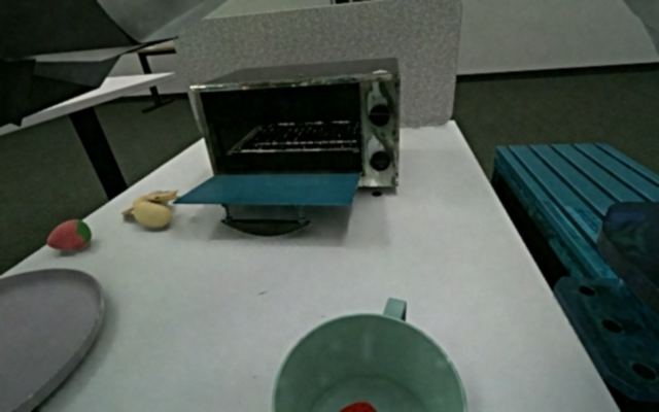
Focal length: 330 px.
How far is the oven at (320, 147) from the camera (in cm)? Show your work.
Physical size ≈ 36.5 cm
Edges: (209, 156), (399, 142)
Size in pixels = √((399 - 209)² + (156 - 142)²) = 191 px
Distance = focal length × physical size / size in pixels = 330 × 36.5 / 191 = 63.1 cm
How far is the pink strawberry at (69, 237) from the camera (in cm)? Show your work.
Physical size ≈ 4.8 cm
Edges: (69, 220), (69, 250)
Size in pixels = 250 - 220 = 30 px
Distance = focal length × physical size / size in pixels = 330 × 4.8 / 30 = 52.8 cm
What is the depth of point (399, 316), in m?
0.277
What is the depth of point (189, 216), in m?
0.608
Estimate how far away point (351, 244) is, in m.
0.492
